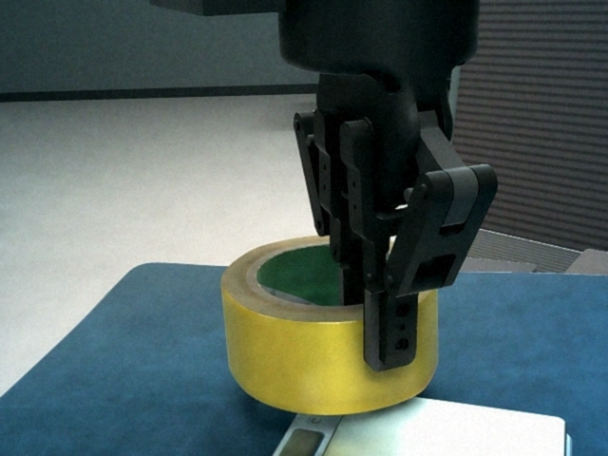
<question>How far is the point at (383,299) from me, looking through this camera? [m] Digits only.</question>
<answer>0.291</answer>
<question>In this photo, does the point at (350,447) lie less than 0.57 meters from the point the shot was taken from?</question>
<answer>yes</answer>
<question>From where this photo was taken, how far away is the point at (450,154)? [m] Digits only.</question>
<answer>0.244</answer>
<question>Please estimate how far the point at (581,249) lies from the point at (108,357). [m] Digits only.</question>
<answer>0.981</answer>
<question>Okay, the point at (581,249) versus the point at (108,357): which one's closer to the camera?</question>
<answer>point at (108,357)</answer>
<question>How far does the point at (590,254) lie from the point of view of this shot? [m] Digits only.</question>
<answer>1.143</answer>
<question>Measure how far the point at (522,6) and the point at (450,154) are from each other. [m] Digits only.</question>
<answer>1.127</answer>
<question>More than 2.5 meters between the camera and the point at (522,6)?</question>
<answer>no</answer>
